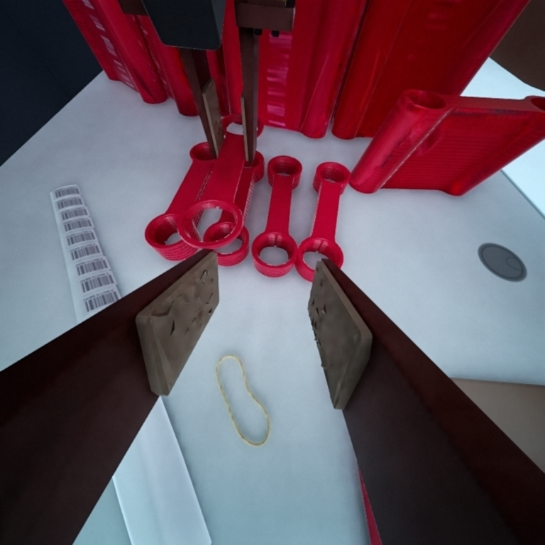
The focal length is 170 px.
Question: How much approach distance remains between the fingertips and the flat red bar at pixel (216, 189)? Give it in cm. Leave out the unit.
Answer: 6.8

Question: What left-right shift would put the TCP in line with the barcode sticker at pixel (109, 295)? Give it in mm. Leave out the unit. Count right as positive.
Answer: -127

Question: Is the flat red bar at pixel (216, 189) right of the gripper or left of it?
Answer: left

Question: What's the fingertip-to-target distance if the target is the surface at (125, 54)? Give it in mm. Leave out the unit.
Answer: 385

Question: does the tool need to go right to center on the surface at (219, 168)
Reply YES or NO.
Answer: NO

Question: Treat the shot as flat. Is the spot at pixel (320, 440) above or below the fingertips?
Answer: below

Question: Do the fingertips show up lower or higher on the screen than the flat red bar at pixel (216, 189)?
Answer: lower

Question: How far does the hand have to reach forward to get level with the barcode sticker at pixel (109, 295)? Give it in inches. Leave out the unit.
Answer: 2.1

